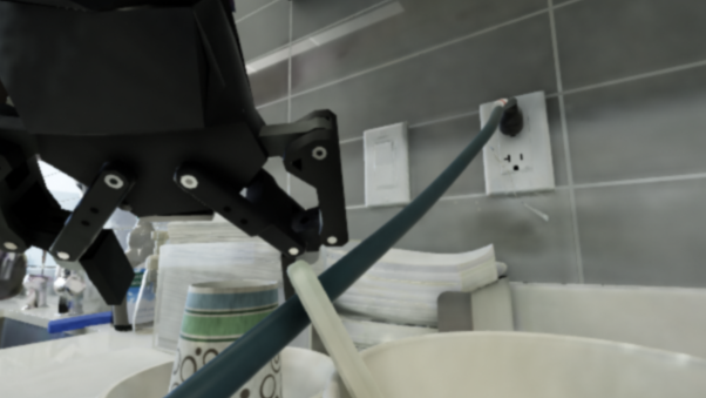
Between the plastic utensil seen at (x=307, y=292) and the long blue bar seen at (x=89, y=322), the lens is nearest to the plastic utensil.
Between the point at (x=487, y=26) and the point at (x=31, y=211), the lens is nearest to the point at (x=31, y=211).
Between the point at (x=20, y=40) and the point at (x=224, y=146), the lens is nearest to the point at (x=20, y=40).
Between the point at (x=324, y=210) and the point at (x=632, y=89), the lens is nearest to the point at (x=324, y=210).
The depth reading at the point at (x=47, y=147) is 12.6 cm.
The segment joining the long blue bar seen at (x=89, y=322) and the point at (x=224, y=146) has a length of 78.1 cm.
